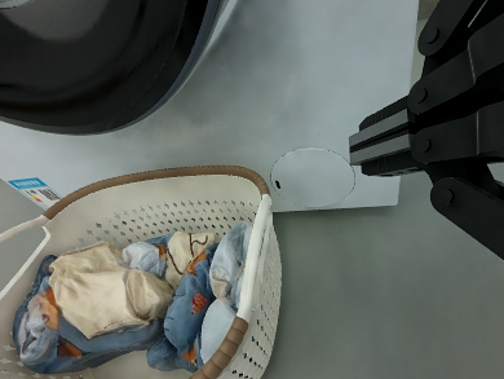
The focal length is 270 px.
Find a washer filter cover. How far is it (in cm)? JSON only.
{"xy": [310, 188], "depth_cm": 35.6}
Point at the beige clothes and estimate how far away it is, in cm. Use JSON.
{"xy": [71, 318], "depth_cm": 28.1}
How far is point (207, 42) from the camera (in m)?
0.172
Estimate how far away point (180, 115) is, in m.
0.293
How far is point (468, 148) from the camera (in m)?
0.079
